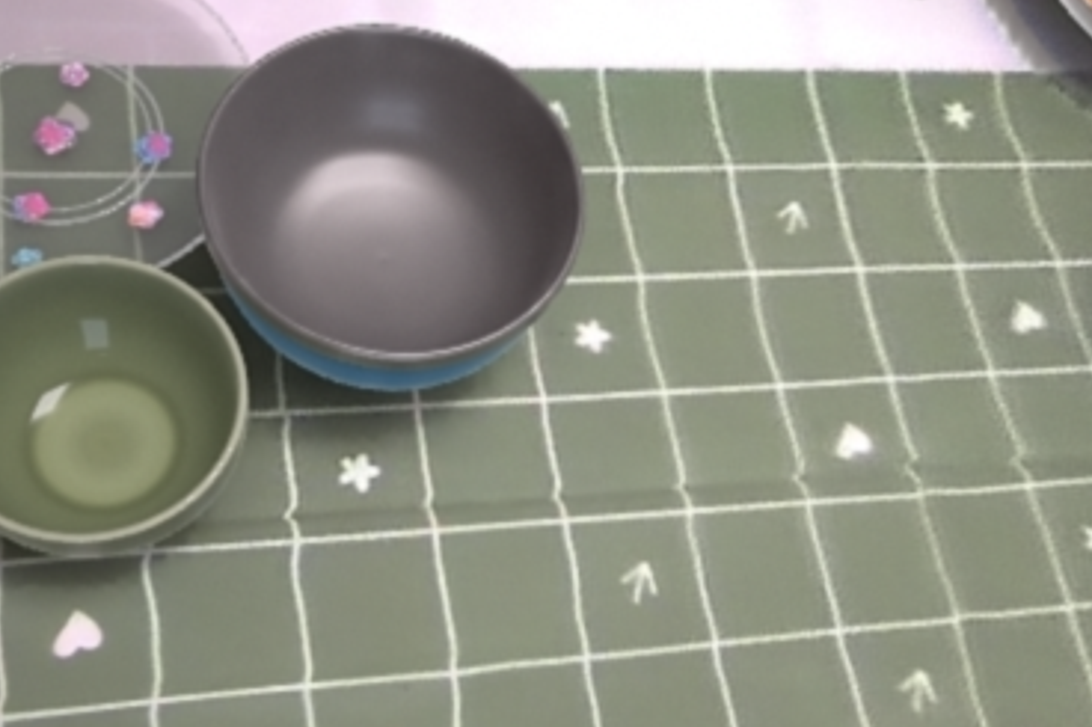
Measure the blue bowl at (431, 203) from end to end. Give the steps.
True span ≈ 12.5 cm
Opposite edges: (309, 36), (476, 370)
Apparent span = √((476 - 309)² + (370 - 36)²) = 373 px
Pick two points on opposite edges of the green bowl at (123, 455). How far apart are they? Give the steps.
True span ≈ 9.5 cm
Opposite edges: (84, 255), (84, 557)
Apparent span = 557 - 255 = 302 px
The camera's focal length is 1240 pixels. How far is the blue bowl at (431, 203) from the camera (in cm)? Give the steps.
Distance from the camera = focal length · true span / apparent span = 1240 · 12.5 / 373 = 41.6 cm
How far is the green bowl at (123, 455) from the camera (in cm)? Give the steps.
Distance from the camera = focal length · true span / apparent span = 1240 · 9.5 / 302 = 39.0 cm
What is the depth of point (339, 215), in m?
0.440
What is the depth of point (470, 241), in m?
0.445
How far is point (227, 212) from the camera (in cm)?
40.8
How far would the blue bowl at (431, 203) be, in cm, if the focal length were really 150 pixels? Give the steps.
Distance from the camera = focal length · true span / apparent span = 150 · 12.5 / 373 = 5.0 cm
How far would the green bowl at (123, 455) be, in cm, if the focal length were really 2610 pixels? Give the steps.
Distance from the camera = focal length · true span / apparent span = 2610 · 9.5 / 302 = 82.1 cm
